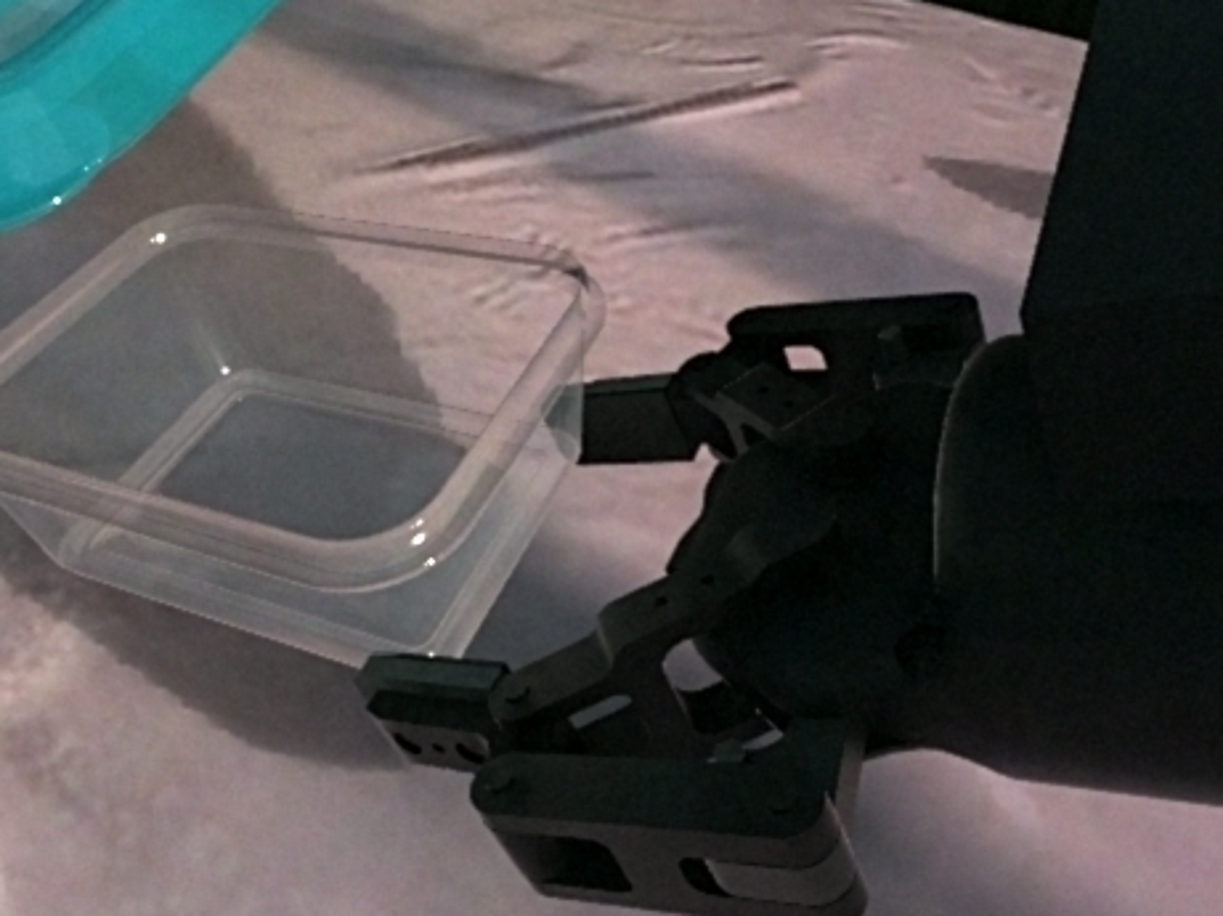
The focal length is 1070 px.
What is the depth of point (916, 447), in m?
0.20
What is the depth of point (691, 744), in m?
0.20
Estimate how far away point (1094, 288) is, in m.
0.10
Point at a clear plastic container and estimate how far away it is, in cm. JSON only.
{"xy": [253, 396], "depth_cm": 31.3}
